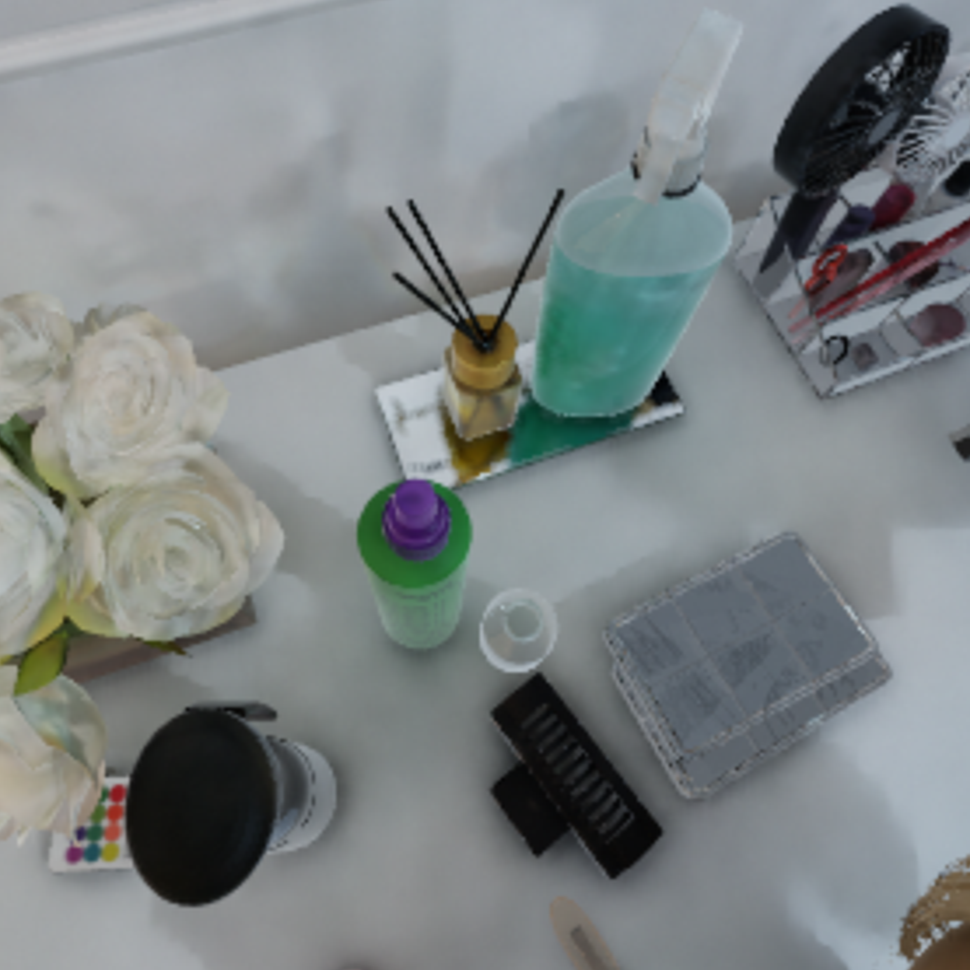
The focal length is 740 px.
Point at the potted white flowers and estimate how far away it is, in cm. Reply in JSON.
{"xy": [1, 509], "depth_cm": 27.1}
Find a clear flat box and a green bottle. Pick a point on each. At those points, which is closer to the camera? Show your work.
Clear flat box: at (765, 604), depth ≈ 40.2 cm
Green bottle: at (414, 618), depth ≈ 34.2 cm
Compare the depths: 34.2 < 40.2
Answer: green bottle
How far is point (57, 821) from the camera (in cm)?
31.7
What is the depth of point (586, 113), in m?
0.588
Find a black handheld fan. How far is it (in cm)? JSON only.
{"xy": [828, 110], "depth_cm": 36.9}
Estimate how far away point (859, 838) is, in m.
0.390
